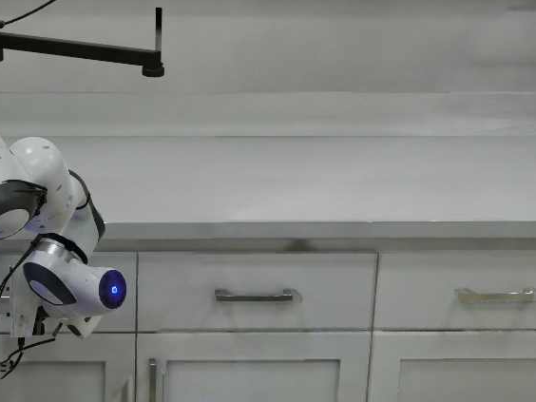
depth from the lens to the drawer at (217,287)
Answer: 2.65 m
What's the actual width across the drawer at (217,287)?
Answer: 0.17 m
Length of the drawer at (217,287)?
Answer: 0.47 m
